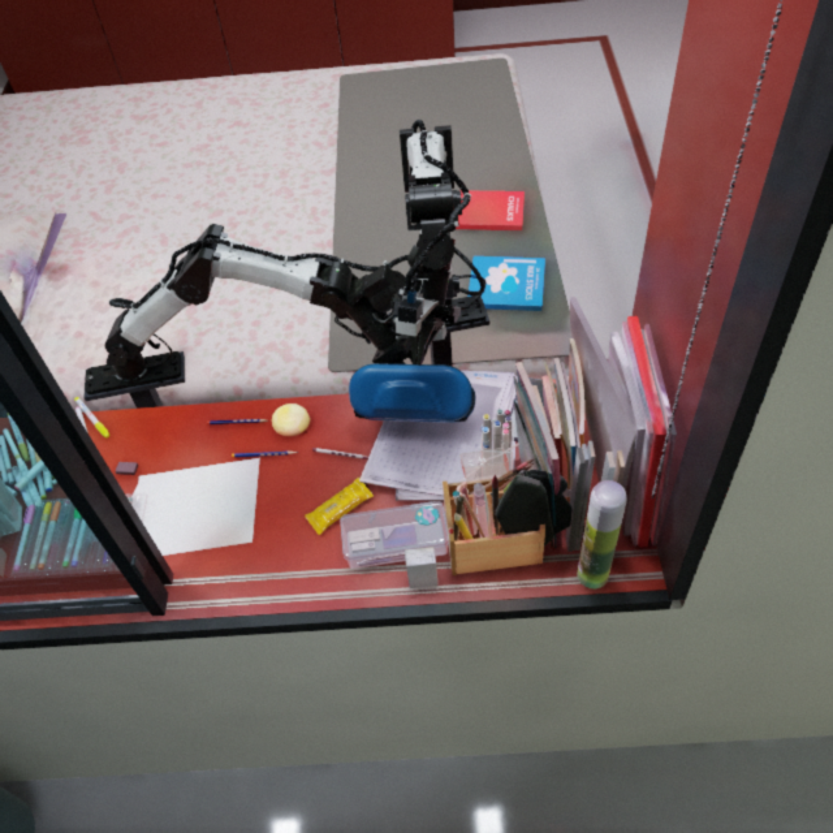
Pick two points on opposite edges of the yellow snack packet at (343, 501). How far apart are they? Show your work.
Real span ≈ 12.4 cm
Edges: (311, 525), (365, 486)
Span in the image = √((365 − 311)² + (525 − 486)²) = 67 px
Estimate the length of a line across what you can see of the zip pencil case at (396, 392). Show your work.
Real span ≈ 23.3 cm
Edges: (348, 391), (474, 394)
Span in the image = √((474 − 348)² + (394 − 391)²) = 126 px
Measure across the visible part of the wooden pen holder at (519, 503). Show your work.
Real span ≈ 20.3 cm
Edges: (446, 523), (571, 507)
Span in the image = √((571 − 446)² + (523 − 507)²) = 126 px
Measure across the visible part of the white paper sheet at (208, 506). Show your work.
Real span ≈ 21.1 cm
Edges: (143, 516), (256, 499)
Span in the image = √((256 − 143)² + (516 − 499)²) = 114 px
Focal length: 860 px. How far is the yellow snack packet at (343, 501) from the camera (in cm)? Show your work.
Depth = focal length × real span / span in the image = 860 × 12.4 / 67 = 159.2 cm
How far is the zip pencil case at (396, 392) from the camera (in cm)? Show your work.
Depth = focal length × real span / span in the image = 860 × 23.3 / 126 = 159.0 cm
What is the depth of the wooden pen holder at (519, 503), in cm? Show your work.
Depth = focal length × real span / span in the image = 860 × 20.3 / 126 = 138.6 cm
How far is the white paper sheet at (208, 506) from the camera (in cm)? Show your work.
Depth = focal length × real span / span in the image = 860 × 21.1 / 114 = 159.2 cm
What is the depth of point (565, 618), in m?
1.464
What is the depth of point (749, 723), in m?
1.918
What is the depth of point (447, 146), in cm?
150.3
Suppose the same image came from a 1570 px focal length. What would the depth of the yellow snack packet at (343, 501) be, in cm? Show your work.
Depth = focal length × real span / span in the image = 1570 × 12.4 / 67 = 290.6 cm
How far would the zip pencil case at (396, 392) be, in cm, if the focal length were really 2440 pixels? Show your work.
Depth = focal length × real span / span in the image = 2440 × 23.3 / 126 = 451.2 cm
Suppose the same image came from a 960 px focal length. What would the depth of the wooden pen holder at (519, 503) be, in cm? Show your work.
Depth = focal length × real span / span in the image = 960 × 20.3 / 126 = 154.7 cm
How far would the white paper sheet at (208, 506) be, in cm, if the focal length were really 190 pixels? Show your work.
Depth = focal length × real span / span in the image = 190 × 21.1 / 114 = 35.2 cm
